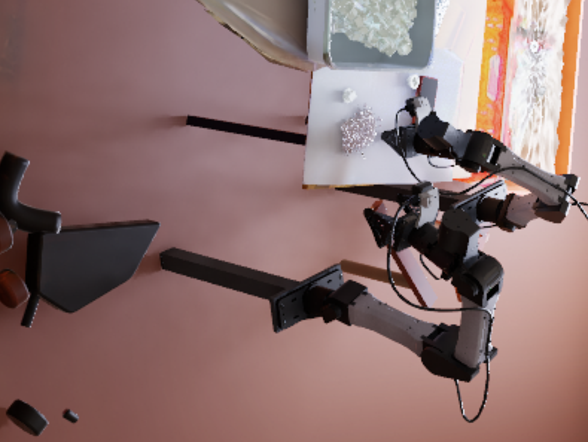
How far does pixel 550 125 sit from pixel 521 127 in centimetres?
14.3

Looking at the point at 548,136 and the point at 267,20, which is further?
the point at 548,136

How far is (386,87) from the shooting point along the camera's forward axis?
2.979 metres

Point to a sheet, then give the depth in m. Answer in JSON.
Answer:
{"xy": [261, 2], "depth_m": 2.664}

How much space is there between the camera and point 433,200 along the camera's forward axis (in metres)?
2.512

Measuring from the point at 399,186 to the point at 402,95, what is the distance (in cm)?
48.0

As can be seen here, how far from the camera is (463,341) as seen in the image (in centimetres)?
257.5

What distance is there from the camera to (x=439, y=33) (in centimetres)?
308.6

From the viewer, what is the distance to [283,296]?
2844mm

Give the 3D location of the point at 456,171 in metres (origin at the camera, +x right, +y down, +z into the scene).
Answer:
(0.394, -0.119, 3.216)

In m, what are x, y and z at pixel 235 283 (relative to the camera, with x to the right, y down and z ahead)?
(-0.131, 0.142, 3.044)

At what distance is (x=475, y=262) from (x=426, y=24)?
636mm

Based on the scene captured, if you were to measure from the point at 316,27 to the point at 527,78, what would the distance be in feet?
3.922

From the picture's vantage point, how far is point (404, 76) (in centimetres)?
301.8

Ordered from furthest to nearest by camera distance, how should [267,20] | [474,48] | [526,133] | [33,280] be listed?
[526,133] → [474,48] → [33,280] → [267,20]

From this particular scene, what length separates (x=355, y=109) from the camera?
291.7 centimetres

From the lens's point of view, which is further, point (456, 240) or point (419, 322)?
point (419, 322)

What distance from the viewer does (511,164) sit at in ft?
9.237
